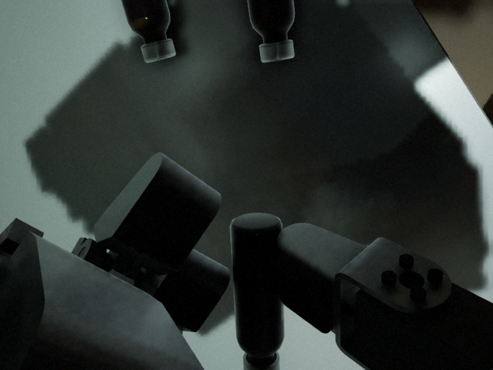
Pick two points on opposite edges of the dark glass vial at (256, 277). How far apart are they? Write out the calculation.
Actual size ≈ 5.7 cm
Opposite edges: (255, 212), (259, 366)
Apparent size = √((259 - 255)² + (366 - 212)²) = 154 px
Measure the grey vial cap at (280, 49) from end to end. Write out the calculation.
Actual size ≈ 1.3 cm
Opposite edges: (260, 53), (293, 48)
Apparent size = √((293 - 260)² + (53 - 48)²) = 33 px
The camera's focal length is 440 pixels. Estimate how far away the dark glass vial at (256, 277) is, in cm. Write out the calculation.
Distance from the camera = focal length × actual size / apparent size = 440 × 5.7 / 154 = 16.3 cm
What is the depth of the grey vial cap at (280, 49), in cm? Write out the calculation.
Distance from the camera = focal length × actual size / apparent size = 440 × 1.3 / 33 = 17.3 cm
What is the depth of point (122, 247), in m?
0.125
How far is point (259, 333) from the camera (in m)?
0.154
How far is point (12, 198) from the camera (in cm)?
24.2
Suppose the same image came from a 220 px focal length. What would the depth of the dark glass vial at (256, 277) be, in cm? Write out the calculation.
Distance from the camera = focal length × actual size / apparent size = 220 × 5.7 / 154 = 8.1 cm
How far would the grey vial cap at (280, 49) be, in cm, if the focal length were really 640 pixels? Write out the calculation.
Distance from the camera = focal length × actual size / apparent size = 640 × 1.3 / 33 = 25.2 cm
